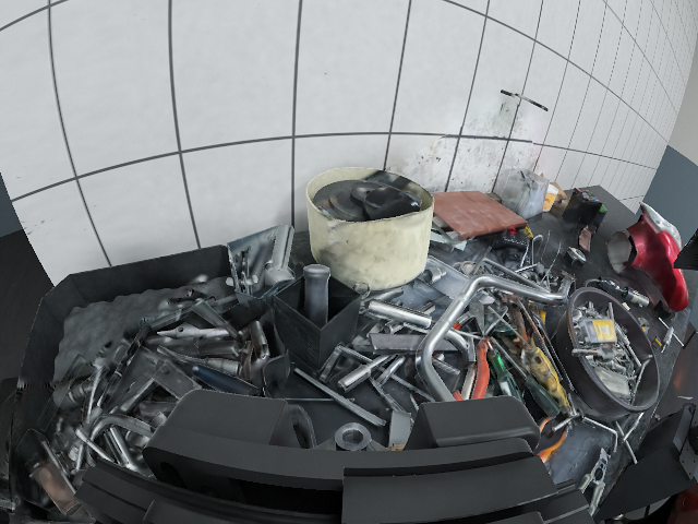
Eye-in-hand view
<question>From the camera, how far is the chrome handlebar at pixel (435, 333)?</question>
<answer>40.7 cm</answer>
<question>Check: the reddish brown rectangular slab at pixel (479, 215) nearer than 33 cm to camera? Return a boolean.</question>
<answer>false</answer>
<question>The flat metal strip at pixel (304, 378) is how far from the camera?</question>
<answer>38.9 cm</answer>
